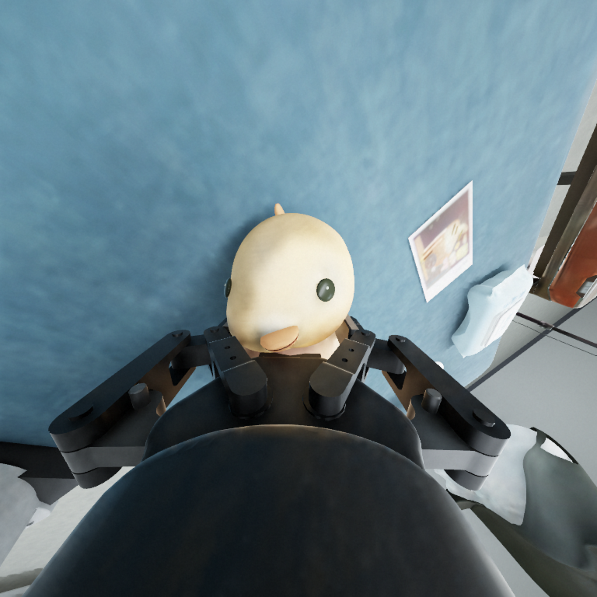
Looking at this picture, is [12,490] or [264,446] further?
[12,490]

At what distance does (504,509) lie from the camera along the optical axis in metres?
0.27

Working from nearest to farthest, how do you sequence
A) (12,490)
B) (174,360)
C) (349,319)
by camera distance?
(174,360) < (349,319) < (12,490)

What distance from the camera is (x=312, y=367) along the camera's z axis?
0.08m

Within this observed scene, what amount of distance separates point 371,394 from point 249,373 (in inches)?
1.79

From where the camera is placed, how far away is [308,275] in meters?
0.09

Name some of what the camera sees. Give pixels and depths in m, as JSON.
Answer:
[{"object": "light blue pack", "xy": [482, 317], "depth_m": 0.307}]

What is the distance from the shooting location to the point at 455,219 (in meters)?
0.22

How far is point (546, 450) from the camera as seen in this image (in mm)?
286

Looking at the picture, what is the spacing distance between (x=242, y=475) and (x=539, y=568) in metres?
0.52

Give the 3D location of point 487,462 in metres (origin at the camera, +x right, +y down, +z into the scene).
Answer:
(0.057, 0.050, 0.053)

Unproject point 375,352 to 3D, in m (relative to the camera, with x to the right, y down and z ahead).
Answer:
(0.045, 0.032, 0.102)

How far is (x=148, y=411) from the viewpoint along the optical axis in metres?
0.06

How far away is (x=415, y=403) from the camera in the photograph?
6.9 centimetres

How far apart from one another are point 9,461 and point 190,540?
0.31 m

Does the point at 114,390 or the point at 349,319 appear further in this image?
the point at 349,319

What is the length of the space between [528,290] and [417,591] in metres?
0.48

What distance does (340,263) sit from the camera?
0.10m
